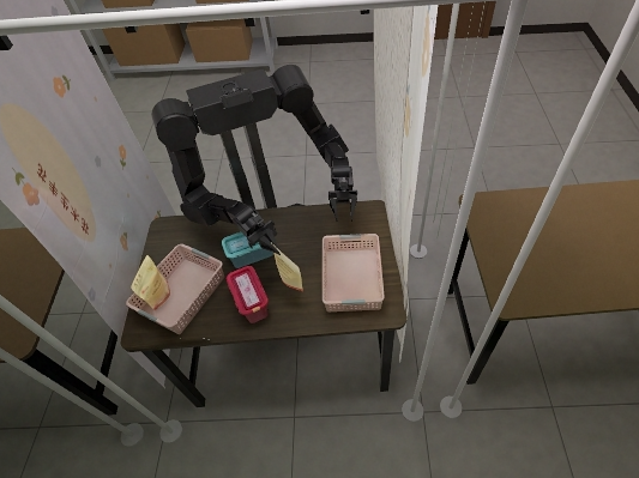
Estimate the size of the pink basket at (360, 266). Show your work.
True size ~ 21.9 cm
Edge pixels: (322, 272), (382, 272)
Size in pixels = 382 - 322 = 60 px
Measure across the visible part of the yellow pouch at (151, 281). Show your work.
True size ~ 11.3 cm
Edge pixels: (138, 295), (160, 273)
Size in pixels = sqrt((160 - 138)**2 + (295 - 273)**2) = 31 px
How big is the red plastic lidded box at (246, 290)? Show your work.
True size ~ 19.4 cm
Edge pixels: (237, 269), (259, 319)
Size in pixels = sqrt((259 - 237)**2 + (319 - 269)**2) = 55 px
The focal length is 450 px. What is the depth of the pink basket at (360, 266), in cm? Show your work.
Depth = focal length * true size / size in pixels = 450 * 21.9 / 60 = 164.2 cm
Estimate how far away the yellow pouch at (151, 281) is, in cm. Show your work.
Depth = focal length * true size / size in pixels = 450 * 11.3 / 31 = 164.0 cm
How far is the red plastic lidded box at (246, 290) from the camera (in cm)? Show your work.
Depth = focal length * true size / size in pixels = 450 * 19.4 / 55 = 158.7 cm
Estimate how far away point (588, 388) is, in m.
2.125
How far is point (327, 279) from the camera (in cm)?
166.9
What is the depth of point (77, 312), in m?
2.473
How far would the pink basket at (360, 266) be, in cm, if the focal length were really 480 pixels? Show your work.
Depth = focal length * true size / size in pixels = 480 * 21.9 / 60 = 175.2 cm
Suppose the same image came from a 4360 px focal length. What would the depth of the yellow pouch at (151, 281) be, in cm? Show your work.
Depth = focal length * true size / size in pixels = 4360 * 11.3 / 31 = 1589.3 cm
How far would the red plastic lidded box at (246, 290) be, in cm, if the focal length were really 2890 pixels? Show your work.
Depth = focal length * true size / size in pixels = 2890 * 19.4 / 55 = 1019.4 cm
